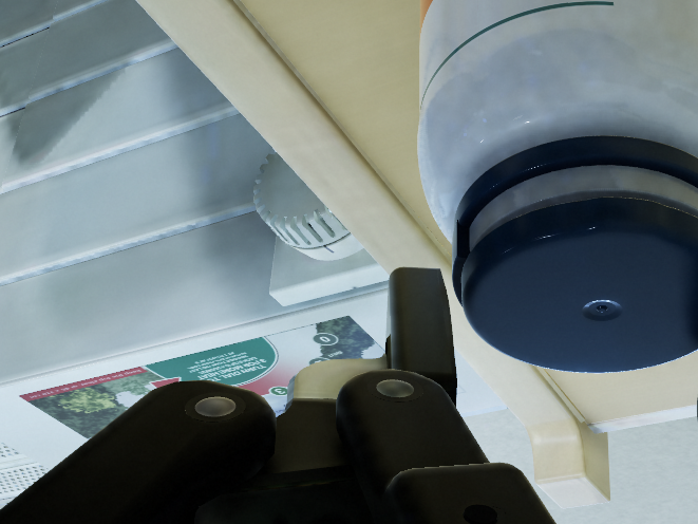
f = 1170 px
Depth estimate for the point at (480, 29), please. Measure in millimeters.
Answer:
167 millimeters.
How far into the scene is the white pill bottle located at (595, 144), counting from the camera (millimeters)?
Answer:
153 millimeters.
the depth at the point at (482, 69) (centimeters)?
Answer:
16.3 centimeters.
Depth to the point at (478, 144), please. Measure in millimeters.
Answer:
162 millimeters.
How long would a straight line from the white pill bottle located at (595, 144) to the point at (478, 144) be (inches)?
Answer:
0.7 inches.
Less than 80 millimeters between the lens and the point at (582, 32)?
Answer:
Nope.
